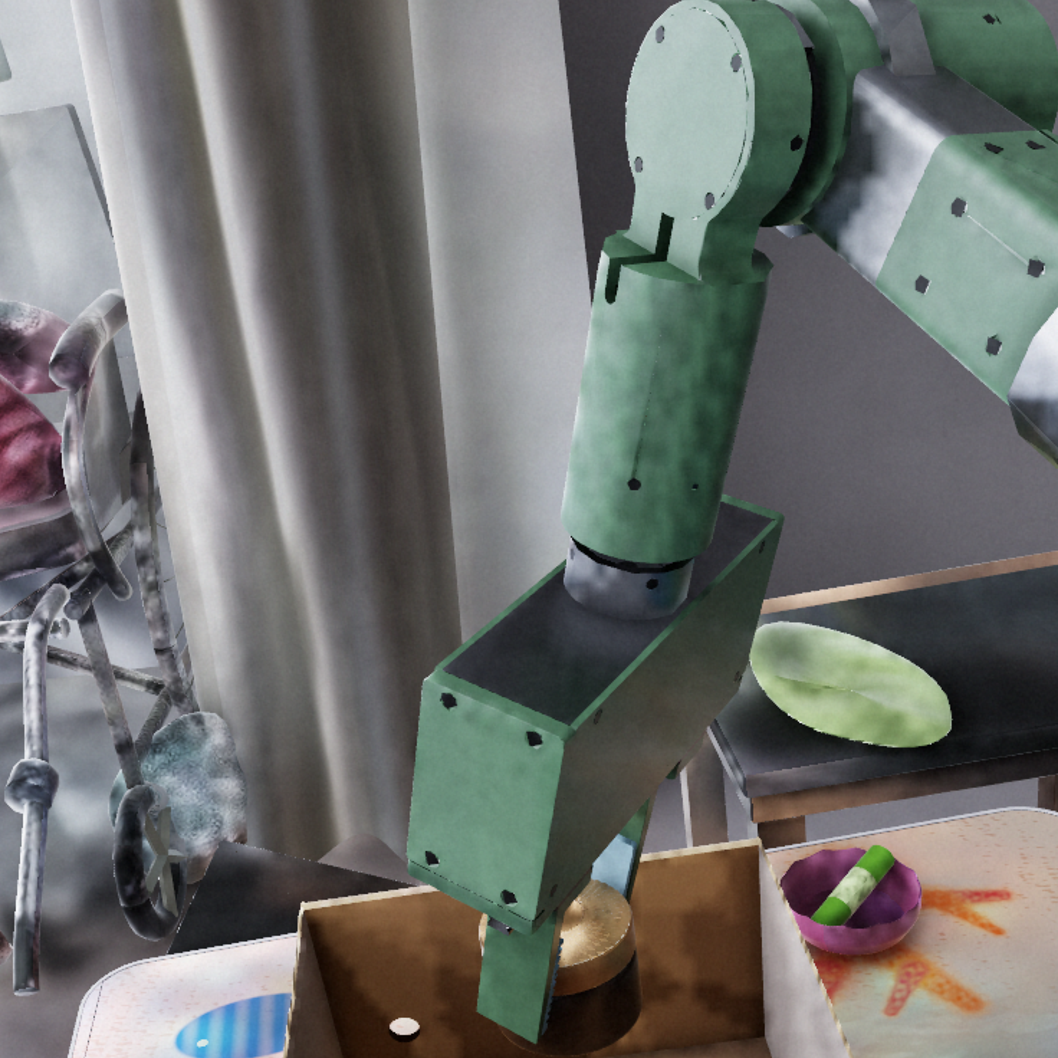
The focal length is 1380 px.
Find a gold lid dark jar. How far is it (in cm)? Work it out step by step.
Pixel: (577, 1017)
Opposite edges: (526, 1050), (641, 985)
Apparent size = sqrt((641 - 526)**2 + (1050 - 985)**2) = 132 px
Real size ~ 4.6 cm
Distance = focal length * real size / apparent size = 1380 * 4.6 / 132 = 48.1 cm
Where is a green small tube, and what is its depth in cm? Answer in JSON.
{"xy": [881, 864], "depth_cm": 72.6}
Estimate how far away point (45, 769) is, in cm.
124.8
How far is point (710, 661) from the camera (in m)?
0.441
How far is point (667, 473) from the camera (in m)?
0.363
